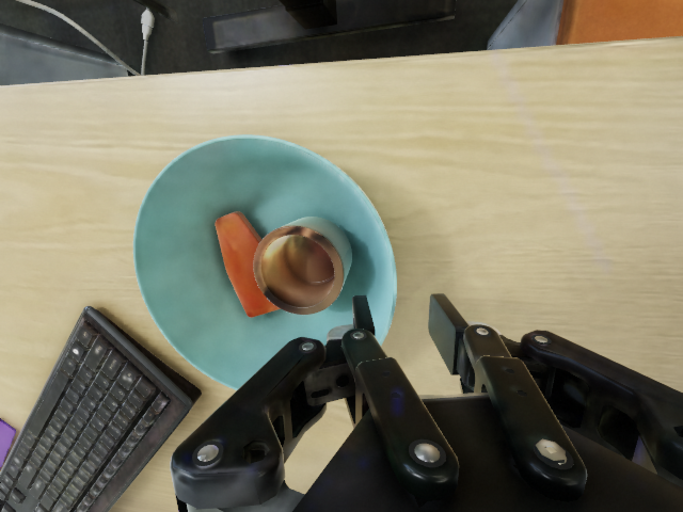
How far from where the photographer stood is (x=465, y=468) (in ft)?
0.238

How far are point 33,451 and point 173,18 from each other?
584 mm

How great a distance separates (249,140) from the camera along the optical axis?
18.5 centimetres

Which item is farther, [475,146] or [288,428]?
[475,146]

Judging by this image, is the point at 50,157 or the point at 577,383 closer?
the point at 577,383

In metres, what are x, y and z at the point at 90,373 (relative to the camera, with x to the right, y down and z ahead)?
(-0.245, 0.115, 0.332)

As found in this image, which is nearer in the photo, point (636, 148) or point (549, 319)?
point (636, 148)

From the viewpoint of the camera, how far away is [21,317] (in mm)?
356

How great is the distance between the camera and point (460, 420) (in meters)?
0.086

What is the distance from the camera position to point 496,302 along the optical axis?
25.3cm

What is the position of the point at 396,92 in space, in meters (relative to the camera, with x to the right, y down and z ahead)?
(0.036, -0.107, 0.222)

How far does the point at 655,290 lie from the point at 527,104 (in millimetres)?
154

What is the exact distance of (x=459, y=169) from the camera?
0.753 ft

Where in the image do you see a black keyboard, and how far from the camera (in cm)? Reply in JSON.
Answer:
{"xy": [106, 427], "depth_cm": 35.0}

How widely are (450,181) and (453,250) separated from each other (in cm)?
4.9

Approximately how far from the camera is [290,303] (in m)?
0.235

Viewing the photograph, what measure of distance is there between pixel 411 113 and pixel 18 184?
1.131 ft

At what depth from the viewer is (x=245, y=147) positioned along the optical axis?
20.4 centimetres
